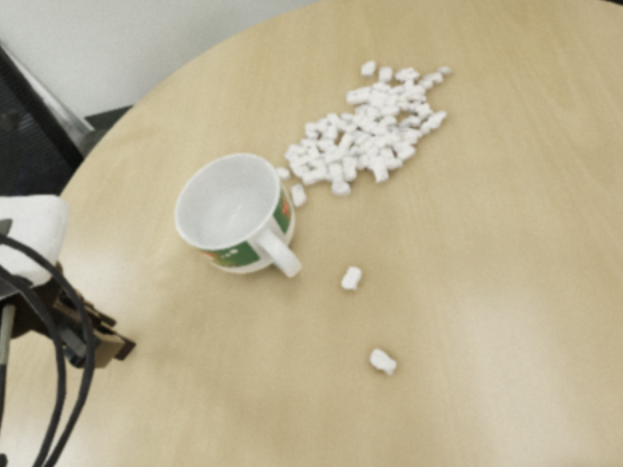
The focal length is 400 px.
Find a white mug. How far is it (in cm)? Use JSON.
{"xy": [236, 211], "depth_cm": 50.1}
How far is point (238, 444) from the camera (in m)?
0.356
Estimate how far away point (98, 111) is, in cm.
201.1
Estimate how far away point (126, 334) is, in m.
0.460
